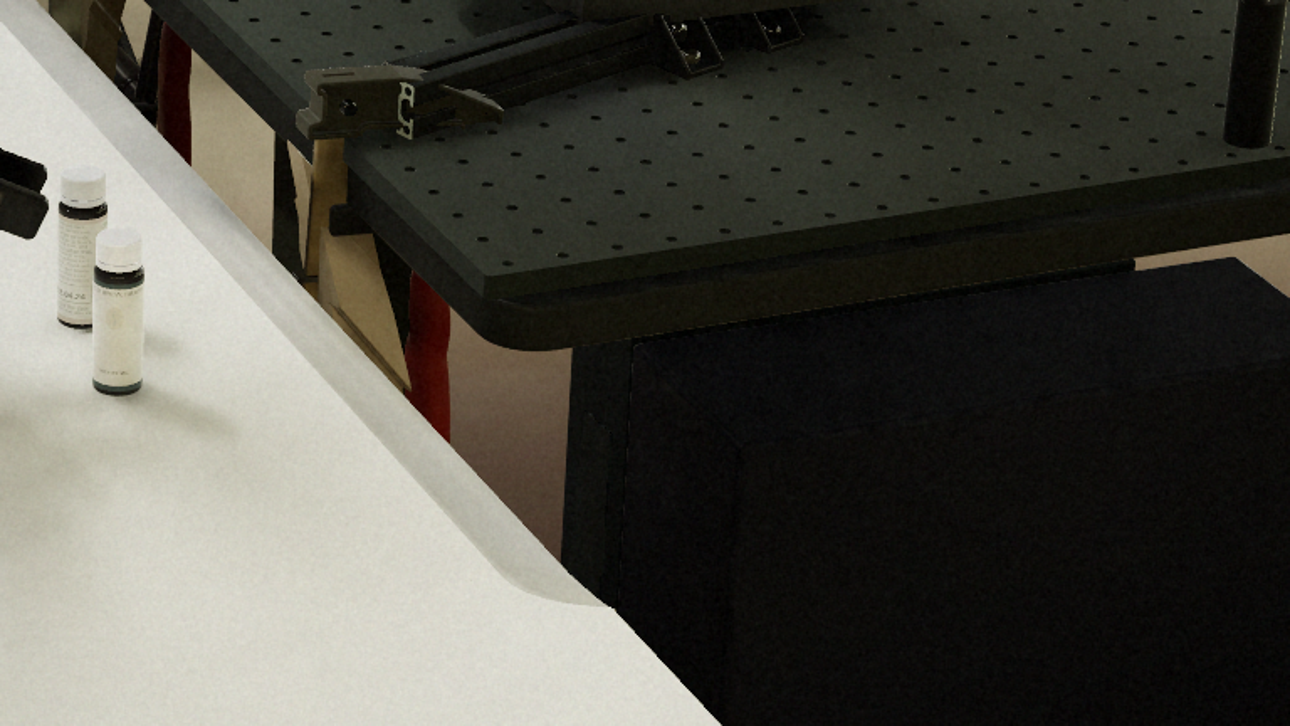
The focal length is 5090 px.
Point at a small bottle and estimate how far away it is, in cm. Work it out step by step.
Position in the image: (125, 291)
Opposite edges: (92, 327), (144, 327)
Size in pixels = 144 - 92 = 52 px
Real size ~ 2.4 cm
Distance = focal length * real size / size in pixels = 5090 * 2.4 / 52 = 234.9 cm
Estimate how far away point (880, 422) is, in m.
3.019
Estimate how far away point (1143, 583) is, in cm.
315.4
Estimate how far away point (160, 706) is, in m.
2.141
